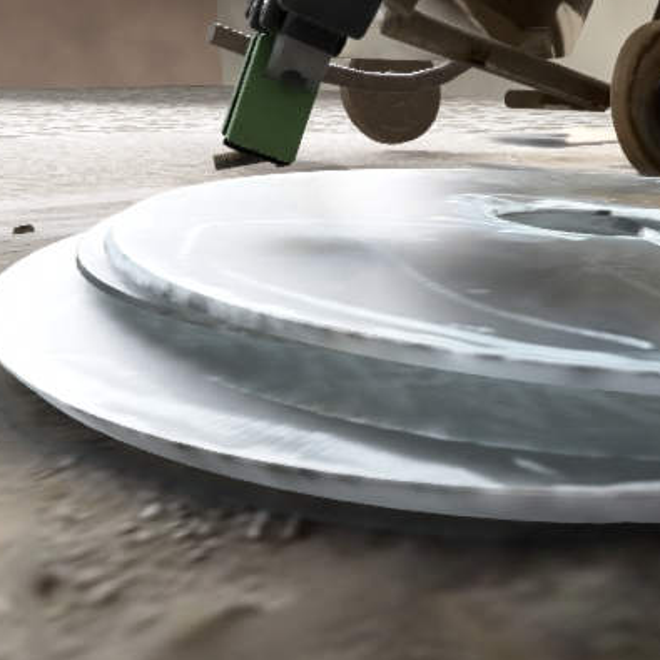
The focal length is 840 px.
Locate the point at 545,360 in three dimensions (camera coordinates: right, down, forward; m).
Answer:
(0.043, 0.006, 0.164)

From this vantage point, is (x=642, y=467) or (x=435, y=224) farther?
(x=435, y=224)

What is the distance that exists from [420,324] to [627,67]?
85.1 centimetres

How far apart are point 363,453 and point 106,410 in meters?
0.06

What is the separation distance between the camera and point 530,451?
172mm

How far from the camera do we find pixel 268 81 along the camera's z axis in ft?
0.90

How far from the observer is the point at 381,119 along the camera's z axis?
4.958 feet

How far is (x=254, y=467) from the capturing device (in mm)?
175

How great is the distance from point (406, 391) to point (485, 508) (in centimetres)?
4.8

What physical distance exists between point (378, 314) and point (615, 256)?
10.1 centimetres

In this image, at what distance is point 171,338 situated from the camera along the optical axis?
24.7 centimetres

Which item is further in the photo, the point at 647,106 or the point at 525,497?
the point at 647,106

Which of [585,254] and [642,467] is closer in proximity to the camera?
[642,467]

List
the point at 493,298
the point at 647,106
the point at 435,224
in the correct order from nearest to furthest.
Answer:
1. the point at 493,298
2. the point at 435,224
3. the point at 647,106

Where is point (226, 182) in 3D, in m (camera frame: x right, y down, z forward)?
(-0.049, -0.071, 0.412)

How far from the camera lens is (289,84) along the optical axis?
274mm

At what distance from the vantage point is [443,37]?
864 mm

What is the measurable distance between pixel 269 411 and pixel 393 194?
0.21 m

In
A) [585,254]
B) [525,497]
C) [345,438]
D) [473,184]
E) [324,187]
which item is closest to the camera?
[525,497]

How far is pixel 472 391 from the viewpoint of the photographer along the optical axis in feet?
0.67

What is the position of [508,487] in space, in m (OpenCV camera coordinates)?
(0.034, 0.030, 0.158)

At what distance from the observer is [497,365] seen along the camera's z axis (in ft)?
0.55
